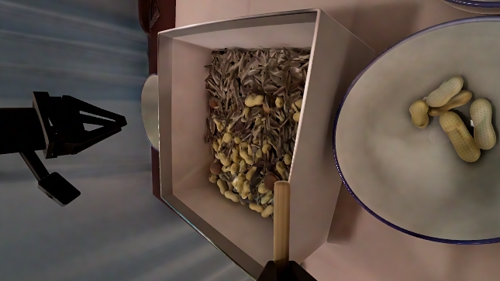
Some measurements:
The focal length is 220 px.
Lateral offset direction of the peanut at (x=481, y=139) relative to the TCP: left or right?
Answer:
right
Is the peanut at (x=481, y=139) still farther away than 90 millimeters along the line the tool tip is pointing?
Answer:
no
